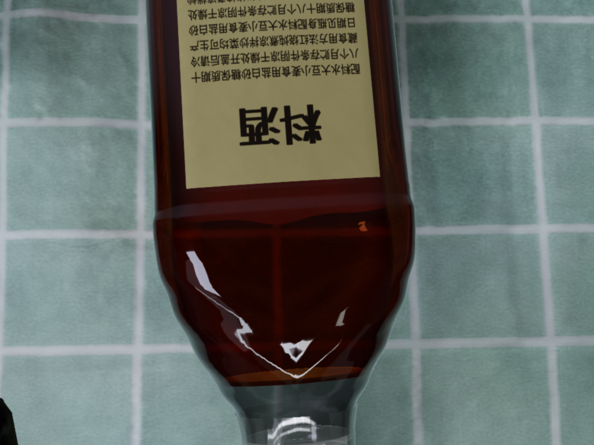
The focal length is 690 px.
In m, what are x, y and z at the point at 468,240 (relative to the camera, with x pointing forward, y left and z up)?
(0.242, -0.060, -0.006)

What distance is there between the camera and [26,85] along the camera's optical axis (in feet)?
0.786

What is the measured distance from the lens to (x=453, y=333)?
0.237 m

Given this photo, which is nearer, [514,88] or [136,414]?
[136,414]

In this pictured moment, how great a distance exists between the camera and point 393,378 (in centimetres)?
23.4

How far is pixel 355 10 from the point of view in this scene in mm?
191

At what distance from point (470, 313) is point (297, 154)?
0.095 meters

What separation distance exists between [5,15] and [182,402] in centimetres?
14.9

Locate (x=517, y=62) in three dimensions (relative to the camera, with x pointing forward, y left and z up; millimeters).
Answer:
(252, -81, 59)

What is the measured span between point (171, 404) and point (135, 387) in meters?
0.013

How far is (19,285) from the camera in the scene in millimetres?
234

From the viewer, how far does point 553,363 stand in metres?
0.236

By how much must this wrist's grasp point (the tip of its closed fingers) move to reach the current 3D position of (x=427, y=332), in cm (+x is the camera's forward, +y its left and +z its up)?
(12.3, -4.1, -0.2)

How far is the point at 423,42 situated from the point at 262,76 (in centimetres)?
9.1

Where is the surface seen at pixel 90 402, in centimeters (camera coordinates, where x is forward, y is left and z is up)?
(22.9, 6.9, -6.0)

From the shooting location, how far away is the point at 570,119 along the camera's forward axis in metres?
0.249

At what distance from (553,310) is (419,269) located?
4.9 cm

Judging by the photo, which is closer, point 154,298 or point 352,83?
point 352,83

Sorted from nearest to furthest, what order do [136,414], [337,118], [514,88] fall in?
[337,118] → [136,414] → [514,88]

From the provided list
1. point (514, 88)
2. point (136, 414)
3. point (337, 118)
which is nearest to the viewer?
point (337, 118)

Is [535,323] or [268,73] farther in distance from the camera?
[535,323]

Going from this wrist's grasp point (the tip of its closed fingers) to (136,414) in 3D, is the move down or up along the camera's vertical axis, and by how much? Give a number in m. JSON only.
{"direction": "down", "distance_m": 0.028}

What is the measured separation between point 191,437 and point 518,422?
0.364 feet

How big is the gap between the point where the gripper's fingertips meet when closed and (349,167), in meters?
0.088

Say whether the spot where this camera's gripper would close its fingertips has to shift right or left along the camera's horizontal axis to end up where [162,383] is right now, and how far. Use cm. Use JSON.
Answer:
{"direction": "left", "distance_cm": 4.9}

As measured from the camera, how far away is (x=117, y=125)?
0.242 m

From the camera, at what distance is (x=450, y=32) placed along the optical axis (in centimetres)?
25.2
